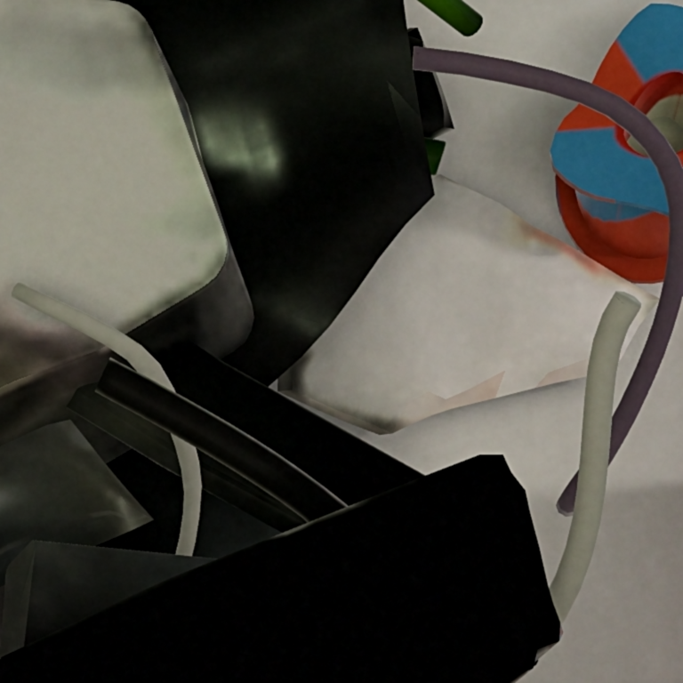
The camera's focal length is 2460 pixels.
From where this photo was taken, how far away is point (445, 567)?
29.7 cm.
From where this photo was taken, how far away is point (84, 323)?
45.3 cm.
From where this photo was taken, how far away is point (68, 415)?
48.7 cm.
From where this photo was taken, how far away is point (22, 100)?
48.0 cm.
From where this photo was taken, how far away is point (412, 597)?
29.5 cm.
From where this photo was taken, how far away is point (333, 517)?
30.5 cm.
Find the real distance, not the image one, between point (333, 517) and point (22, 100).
19.8 cm.
